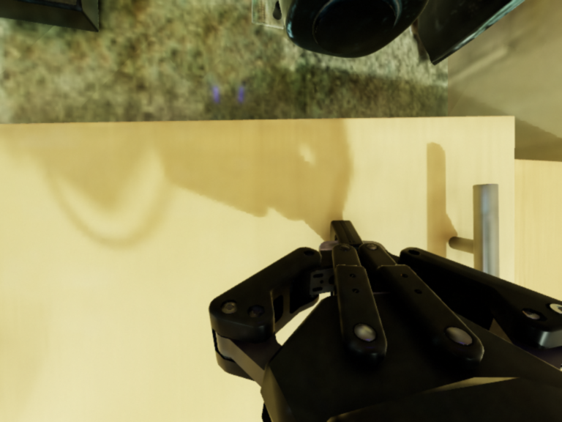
What is the range offset of the point at (273,38) behind the point at (3,393)?
Answer:
From the camera, the point at (273,38) is more distant than the point at (3,393) by 36.1 cm.
From the camera, how far is the point at (120,281)?
Answer:
The point at (120,281) is at a depth of 17.2 cm.
Note to self: check how much farther the point at (276,97) is from the camera than the point at (285,141).
Answer:
Subtracting the depth of the point at (285,141) from that of the point at (276,97) gives 36.6 cm.
I'm trying to figure out if the point at (90,42) or the point at (84,252) is closer to the camera. Which?
Answer:
The nearer to the camera, of the point at (90,42) and the point at (84,252), is the point at (84,252).
